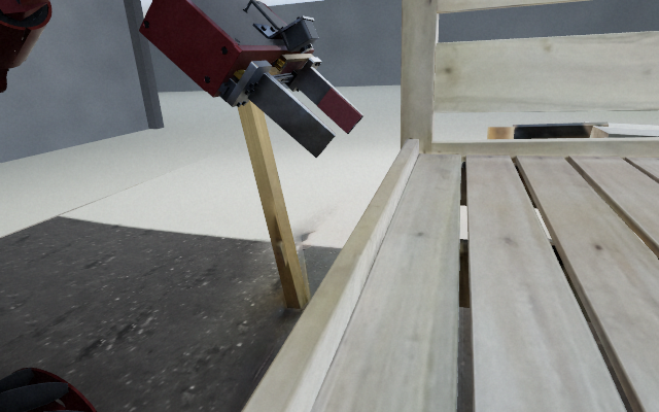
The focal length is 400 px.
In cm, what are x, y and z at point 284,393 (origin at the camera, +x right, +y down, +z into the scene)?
(-1.8, 7.7, 16.5)

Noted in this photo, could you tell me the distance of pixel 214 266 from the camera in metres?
1.186

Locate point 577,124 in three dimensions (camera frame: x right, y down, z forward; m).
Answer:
(0.647, -0.214, 1.056)

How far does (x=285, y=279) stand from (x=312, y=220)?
597mm

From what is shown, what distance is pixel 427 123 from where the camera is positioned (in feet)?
2.099

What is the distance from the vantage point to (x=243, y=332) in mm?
876

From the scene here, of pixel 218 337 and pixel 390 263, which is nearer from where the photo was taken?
pixel 390 263

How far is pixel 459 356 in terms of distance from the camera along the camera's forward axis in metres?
0.770

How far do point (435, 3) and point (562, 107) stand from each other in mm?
236

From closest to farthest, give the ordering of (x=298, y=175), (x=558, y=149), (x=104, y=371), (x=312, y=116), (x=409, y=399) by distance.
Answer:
(x=409, y=399) < (x=312, y=116) < (x=558, y=149) < (x=104, y=371) < (x=298, y=175)

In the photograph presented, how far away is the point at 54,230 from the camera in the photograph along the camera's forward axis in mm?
1515

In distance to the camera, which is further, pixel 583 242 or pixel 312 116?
pixel 583 242

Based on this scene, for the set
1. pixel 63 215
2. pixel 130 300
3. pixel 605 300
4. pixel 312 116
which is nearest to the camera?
pixel 605 300

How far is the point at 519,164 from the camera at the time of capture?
1.891 feet

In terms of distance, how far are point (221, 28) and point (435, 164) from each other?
38.6 cm

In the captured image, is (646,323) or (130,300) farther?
(130,300)

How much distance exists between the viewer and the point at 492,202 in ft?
1.408

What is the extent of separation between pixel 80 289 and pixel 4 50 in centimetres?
81.2

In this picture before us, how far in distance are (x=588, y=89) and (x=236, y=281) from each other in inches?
34.95

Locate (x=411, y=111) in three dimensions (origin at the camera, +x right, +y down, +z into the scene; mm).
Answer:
(130, -149, 641)

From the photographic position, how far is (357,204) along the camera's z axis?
164.5 centimetres

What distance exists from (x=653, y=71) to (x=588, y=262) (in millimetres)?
396

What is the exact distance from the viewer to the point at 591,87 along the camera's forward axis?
0.560 meters
